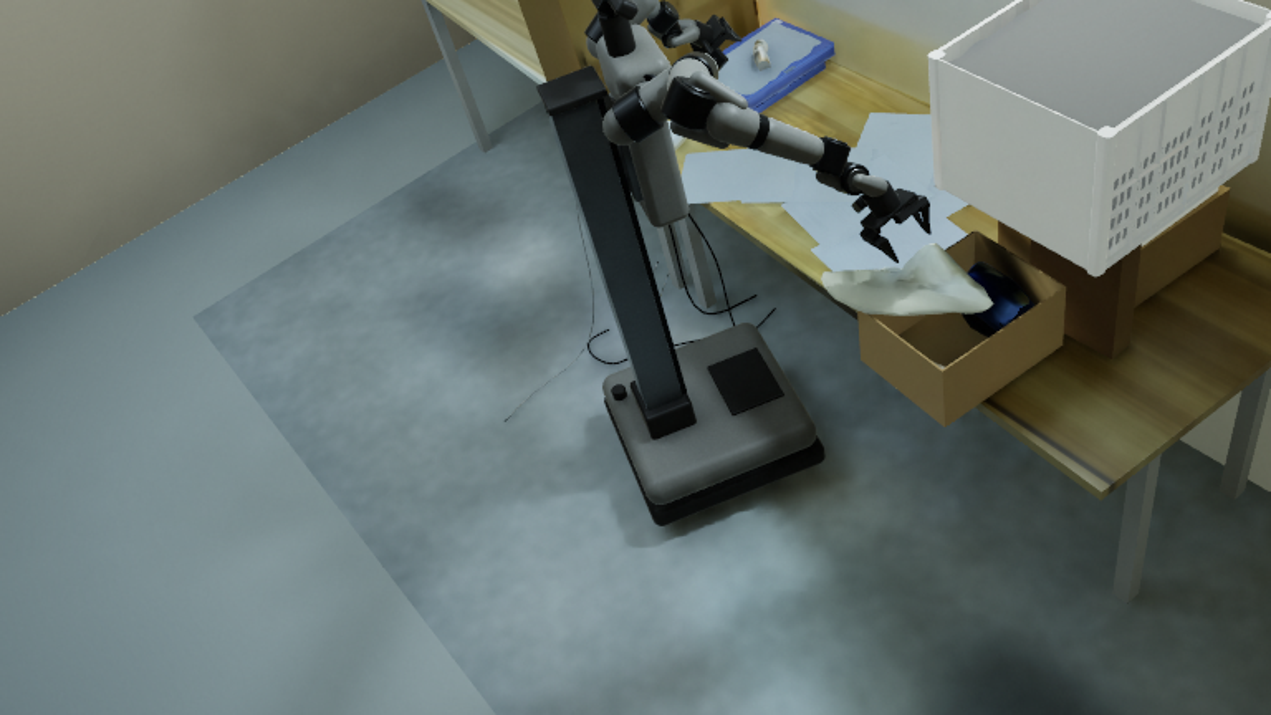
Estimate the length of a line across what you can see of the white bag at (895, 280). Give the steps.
Physical size: about 29.2 cm
Endpoints: (822, 282), (972, 278)
Size in pixels = sqrt((972 - 822)^2 + (282 - 278)^2) = 150 px
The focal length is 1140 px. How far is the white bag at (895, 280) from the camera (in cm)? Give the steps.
Depth = focal length * physical size / size in pixels = 1140 * 29.2 / 150 = 221.9 cm
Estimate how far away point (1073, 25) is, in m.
2.06
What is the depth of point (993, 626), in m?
2.67
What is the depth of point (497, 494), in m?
3.29
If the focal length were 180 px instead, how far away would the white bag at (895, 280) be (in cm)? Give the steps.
Depth = focal length * physical size / size in pixels = 180 * 29.2 / 150 = 35.0 cm
